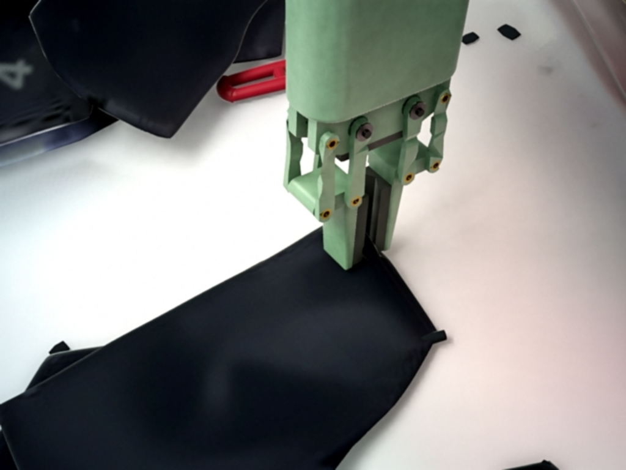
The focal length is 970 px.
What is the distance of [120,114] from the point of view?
635 mm

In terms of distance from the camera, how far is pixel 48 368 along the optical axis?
554mm

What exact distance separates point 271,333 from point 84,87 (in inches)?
8.72

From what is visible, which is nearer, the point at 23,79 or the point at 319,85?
the point at 319,85

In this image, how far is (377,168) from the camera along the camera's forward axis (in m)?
0.543

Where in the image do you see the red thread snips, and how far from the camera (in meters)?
[278, 81], 0.683 meters

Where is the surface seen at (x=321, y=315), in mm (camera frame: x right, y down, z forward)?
(5, 46, 549)

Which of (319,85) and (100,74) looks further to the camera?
(100,74)

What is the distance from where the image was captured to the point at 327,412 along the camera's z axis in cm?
50.2

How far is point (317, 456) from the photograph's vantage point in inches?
19.07

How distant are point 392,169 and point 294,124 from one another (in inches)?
2.81

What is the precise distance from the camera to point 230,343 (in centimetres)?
53.8

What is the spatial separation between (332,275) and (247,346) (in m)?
0.068

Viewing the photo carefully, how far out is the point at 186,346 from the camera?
0.539 m

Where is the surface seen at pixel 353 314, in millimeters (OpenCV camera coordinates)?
(23, 45, 546)

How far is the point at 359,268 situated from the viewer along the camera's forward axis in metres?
0.561

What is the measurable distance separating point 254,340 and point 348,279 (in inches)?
2.58

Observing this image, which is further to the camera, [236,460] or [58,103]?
[58,103]
